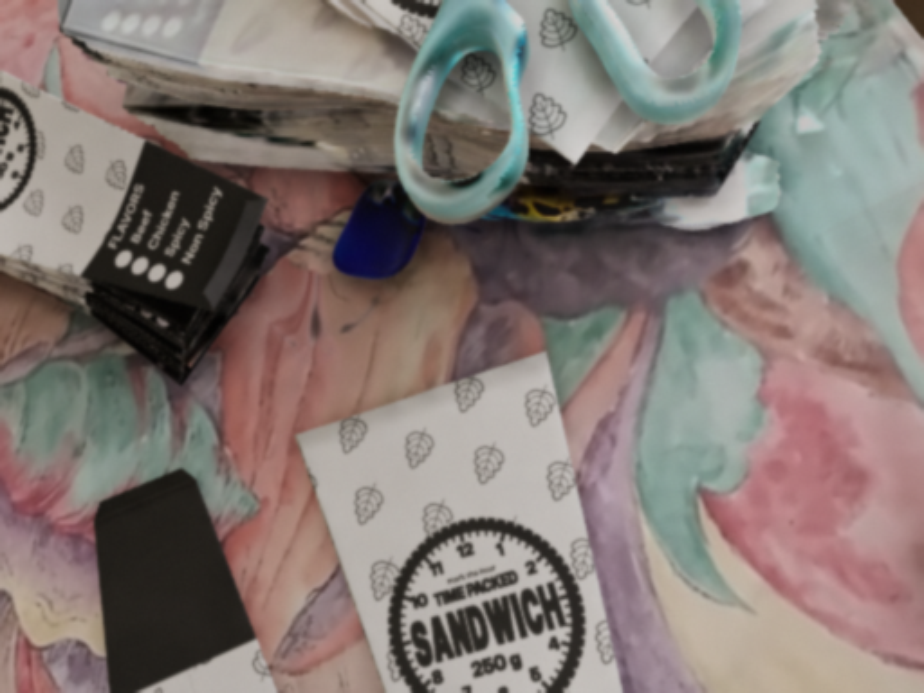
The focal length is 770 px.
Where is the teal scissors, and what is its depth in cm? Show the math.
Pixel: (455, 42)
Opposite edges: (397, 110), (522, 112)
Size in the image = √((522 - 397)² + (112 - 110)²) = 125 px
Real size ≈ 4.2 cm
Distance = focal length × real size / size in the image = 770 × 4.2 / 125 = 25.9 cm
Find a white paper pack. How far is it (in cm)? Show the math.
Pixel: (426, 565)
Opposite edges: (352, 599), (584, 521)
Size in the image = √((584 - 352)² + (599 - 521)²) = 245 px
Real size ≈ 10.3 cm
Distance = focal length × real size / size in the image = 770 × 10.3 / 245 = 32.4 cm
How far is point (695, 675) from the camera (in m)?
0.291
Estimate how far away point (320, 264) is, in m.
0.379
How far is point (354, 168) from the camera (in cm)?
37.8
